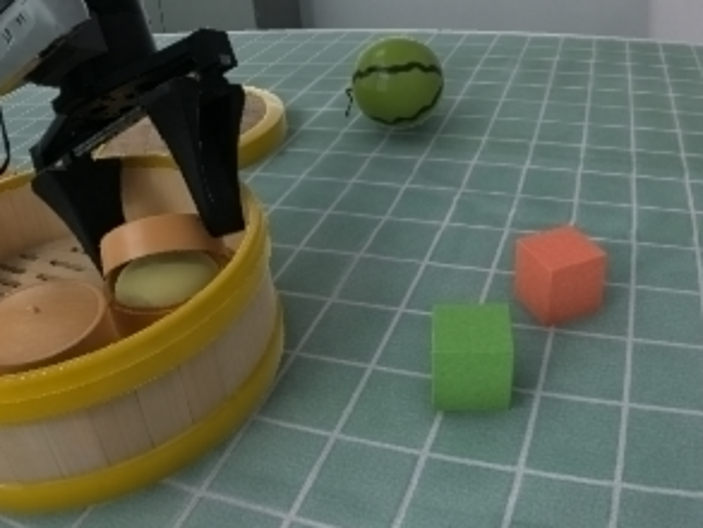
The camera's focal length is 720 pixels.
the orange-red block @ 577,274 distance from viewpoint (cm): 34
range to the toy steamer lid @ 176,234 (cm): 32
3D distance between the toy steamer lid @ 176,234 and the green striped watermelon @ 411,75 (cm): 28
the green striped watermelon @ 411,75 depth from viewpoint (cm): 54
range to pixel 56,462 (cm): 26
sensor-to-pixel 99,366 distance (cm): 25
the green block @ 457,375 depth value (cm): 29
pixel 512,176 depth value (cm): 50
